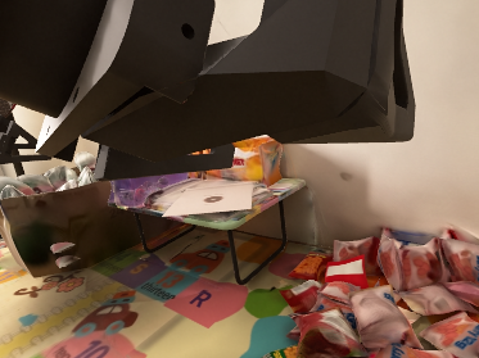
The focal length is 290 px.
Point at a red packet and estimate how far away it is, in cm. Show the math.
Pixel: (353, 270)
Endpoints: (324, 276), (364, 271)
Apparent size = √((364 - 324)² + (276 - 271)²) = 40 px
True size ≈ 7.8 cm
Distance = focal length · true size / apparent size = 290 · 7.8 / 40 = 56.5 cm
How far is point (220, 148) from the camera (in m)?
0.179
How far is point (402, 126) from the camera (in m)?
0.090
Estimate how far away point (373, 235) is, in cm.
66.8
